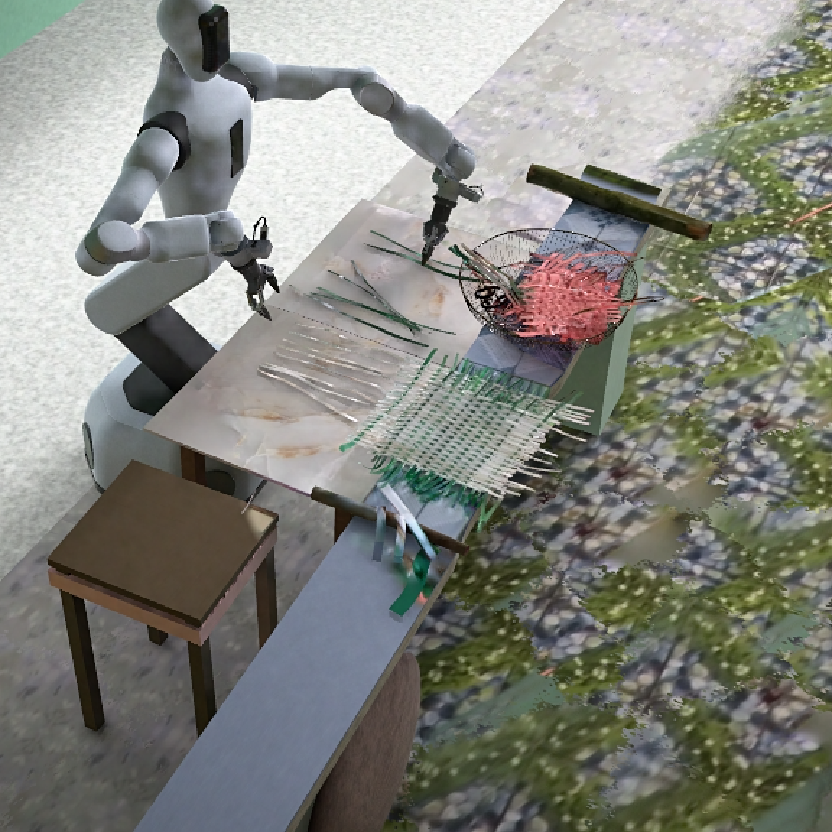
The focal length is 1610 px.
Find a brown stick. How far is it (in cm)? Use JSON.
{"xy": [369, 510], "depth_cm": 356.6}
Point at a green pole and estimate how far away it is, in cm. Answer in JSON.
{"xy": [571, 188], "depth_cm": 452.2}
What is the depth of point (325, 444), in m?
3.918
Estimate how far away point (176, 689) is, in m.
4.152
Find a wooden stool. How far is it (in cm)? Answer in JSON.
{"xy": [185, 538], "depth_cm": 369.6}
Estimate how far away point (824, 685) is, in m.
4.209
